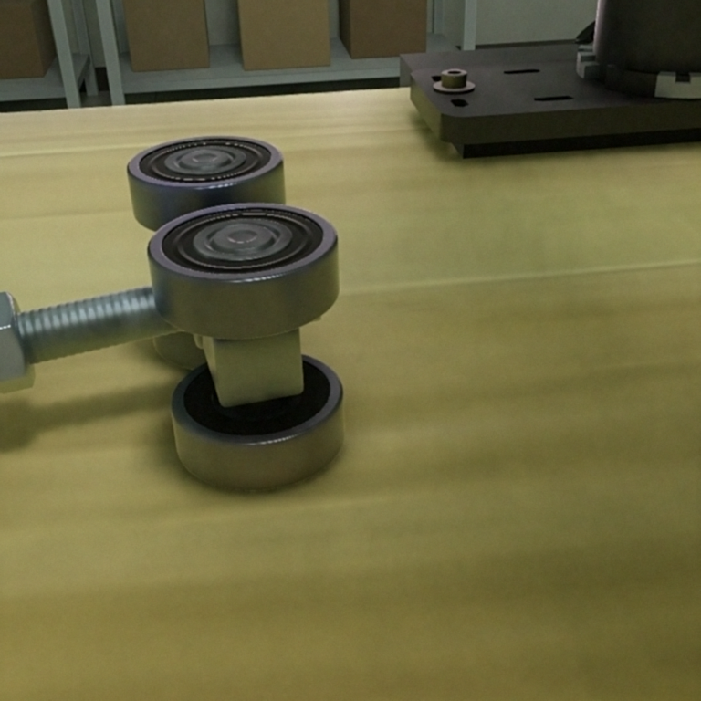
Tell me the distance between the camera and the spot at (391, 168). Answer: approximately 33.4 cm
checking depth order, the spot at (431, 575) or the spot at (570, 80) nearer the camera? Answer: the spot at (431, 575)
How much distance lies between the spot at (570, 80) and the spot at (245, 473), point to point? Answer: approximately 25.0 cm
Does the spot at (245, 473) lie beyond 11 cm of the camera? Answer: yes
